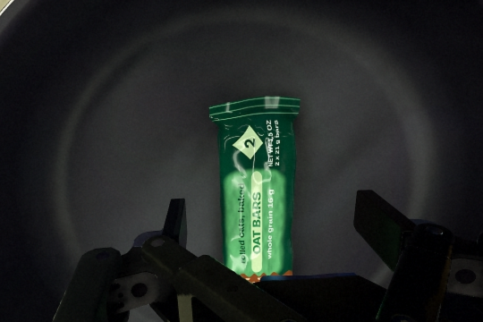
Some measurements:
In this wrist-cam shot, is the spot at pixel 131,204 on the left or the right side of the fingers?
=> left
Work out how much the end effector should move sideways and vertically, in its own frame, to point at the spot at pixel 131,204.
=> 8.0cm to the left; 1.3cm down
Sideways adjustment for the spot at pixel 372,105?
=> 6.3cm to the right
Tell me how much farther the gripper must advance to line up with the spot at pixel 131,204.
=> 2.0cm
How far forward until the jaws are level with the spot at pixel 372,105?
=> 2.3cm
